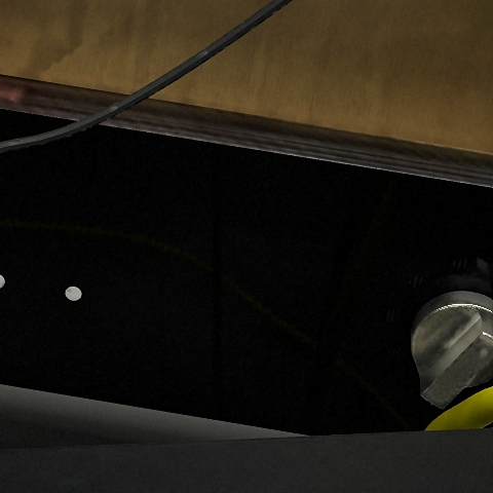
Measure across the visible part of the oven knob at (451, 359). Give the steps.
True size ~ 4.0 cm
Opposite edges: (451, 291), (451, 400)
Size in pixels = 400 - 291 = 109 px
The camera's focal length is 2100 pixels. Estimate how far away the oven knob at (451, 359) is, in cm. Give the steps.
Depth = focal length * true size / size in pixels = 2100 * 4.0 / 109 = 77.1 cm
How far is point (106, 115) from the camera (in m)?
0.713
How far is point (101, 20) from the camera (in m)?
0.783
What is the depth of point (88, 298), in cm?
80.9
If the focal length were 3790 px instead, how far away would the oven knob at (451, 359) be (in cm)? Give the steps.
Depth = focal length * true size / size in pixels = 3790 * 4.0 / 109 = 139.1 cm
